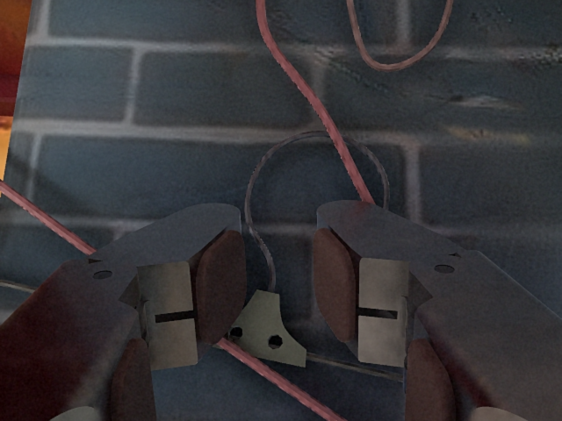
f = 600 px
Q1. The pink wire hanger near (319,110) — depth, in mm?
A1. 216

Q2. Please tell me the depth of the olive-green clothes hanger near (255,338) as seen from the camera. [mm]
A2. 207

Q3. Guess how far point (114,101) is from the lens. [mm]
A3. 242

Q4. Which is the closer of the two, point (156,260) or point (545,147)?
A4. point (156,260)

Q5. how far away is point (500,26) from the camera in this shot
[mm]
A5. 248

